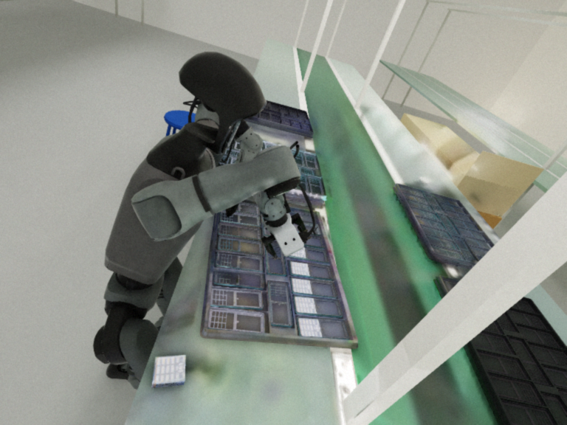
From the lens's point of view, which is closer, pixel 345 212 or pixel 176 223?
pixel 176 223

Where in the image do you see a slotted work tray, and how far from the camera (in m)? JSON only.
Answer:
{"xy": [290, 335], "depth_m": 0.703}

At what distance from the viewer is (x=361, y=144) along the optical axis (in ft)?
6.409

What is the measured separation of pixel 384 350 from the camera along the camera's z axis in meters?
0.772

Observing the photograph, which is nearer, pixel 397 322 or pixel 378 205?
pixel 397 322

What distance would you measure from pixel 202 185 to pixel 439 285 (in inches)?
35.18

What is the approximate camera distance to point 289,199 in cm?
115.5

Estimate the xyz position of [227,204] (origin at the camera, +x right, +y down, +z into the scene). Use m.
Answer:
(-0.083, -0.012, 0.449)

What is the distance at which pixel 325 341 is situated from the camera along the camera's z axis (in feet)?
2.365

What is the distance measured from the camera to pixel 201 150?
541 millimetres

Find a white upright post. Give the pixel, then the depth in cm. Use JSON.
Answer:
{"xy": [370, 389], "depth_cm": 55.4}

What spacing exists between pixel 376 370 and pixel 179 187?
1.519ft

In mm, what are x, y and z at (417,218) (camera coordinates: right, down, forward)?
(580, 27, 1327)

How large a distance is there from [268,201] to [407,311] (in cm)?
57.7

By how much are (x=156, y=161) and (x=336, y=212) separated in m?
0.838

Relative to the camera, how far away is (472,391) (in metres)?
0.752

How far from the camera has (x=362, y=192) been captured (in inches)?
56.00

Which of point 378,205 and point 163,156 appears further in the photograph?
point 378,205

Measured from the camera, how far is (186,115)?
2267 mm
